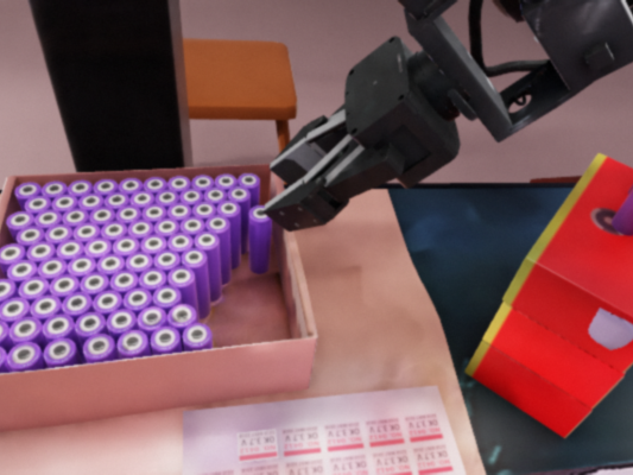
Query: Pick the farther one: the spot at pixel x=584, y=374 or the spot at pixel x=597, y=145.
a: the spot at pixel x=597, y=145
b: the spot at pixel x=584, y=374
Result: a: the spot at pixel x=597, y=145
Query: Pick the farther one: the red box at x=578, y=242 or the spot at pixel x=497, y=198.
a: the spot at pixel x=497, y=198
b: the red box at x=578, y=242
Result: a: the spot at pixel x=497, y=198
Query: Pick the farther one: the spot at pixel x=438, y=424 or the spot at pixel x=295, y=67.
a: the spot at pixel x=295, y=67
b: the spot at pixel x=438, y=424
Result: a: the spot at pixel x=295, y=67
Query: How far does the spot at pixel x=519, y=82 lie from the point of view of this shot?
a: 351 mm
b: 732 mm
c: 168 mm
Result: a: 351 mm
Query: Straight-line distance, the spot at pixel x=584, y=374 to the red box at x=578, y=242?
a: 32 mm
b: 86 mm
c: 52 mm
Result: b: 86 mm
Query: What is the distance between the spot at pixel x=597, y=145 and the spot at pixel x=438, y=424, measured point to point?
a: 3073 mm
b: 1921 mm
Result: b: 1921 mm
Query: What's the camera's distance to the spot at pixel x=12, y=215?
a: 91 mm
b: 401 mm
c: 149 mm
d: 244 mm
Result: b: 401 mm
